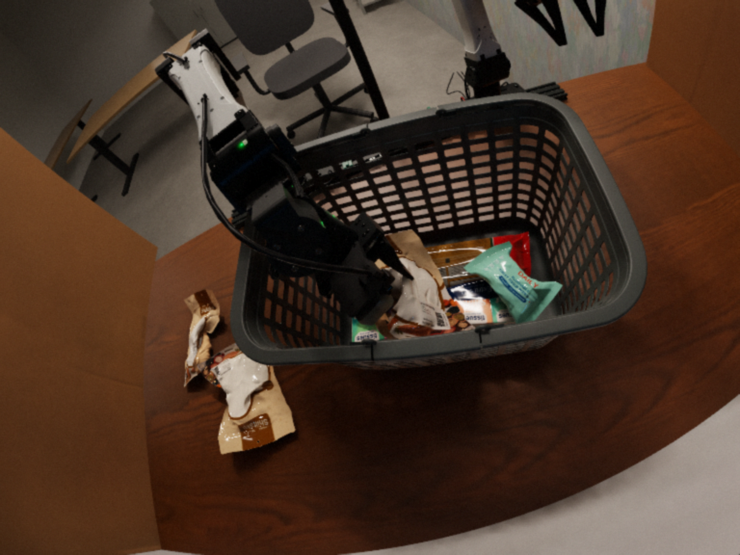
- At what distance from the camera does the grey plastic basket at (465, 121) appear?
[A] 61 centimetres
[B] 41 centimetres
- B
- Judging by depth only, is point (118, 254) nearer to the viewer than point (462, 142)?
[A] Yes
[B] No
- B
- Tell me the distance between the grey plastic basket at (465, 121) and point (163, 488).
[A] 250 centimetres
[B] 94 centimetres
[C] 153 centimetres
[D] 58 centimetres
- B
- How far back from the lens is point (417, 459)?
[A] 109 centimetres
[B] 23 centimetres
[C] 50 centimetres
- C
- Is it the case that point (312, 60) is closer to the camera than point (127, 390)?
[A] No
[B] Yes
- A
